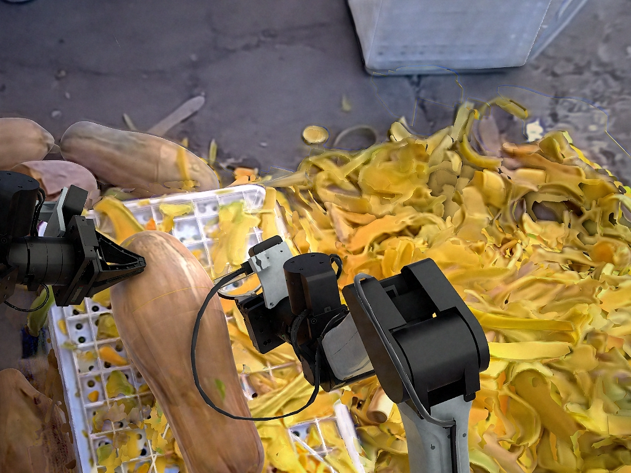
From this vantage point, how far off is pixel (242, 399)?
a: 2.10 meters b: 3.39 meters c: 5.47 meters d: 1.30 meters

d

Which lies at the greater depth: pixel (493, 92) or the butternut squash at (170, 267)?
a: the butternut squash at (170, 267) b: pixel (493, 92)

b

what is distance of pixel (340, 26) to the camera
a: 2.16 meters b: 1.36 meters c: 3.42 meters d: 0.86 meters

a

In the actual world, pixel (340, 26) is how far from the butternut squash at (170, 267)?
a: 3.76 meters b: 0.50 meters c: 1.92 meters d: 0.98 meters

d

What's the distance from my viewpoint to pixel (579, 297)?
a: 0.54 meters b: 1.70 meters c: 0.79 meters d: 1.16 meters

b

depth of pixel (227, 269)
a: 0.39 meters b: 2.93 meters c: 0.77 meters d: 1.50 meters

d

